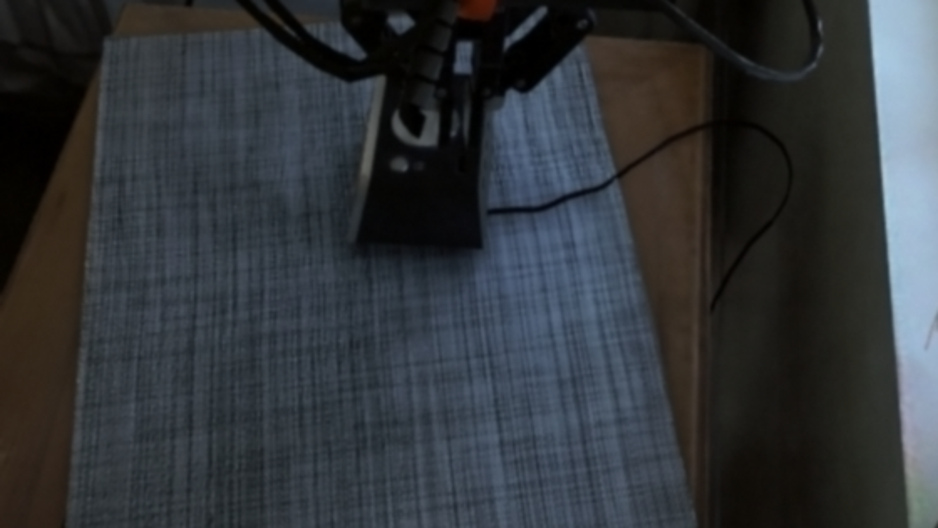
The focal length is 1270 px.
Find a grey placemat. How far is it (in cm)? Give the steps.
Pixel: (446, 443)
Edge pixels: (78, 350), (643, 279)
Apparent span = sqrt((643 - 78)^2 + (350 - 279)^2) = 569 px
Physical span ≈ 33.2 cm
Distance = focal length * physical span / apparent span = 1270 * 33.2 / 569 = 74.1 cm
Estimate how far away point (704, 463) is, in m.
0.705
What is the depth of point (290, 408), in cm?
71.6
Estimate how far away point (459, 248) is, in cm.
78.2
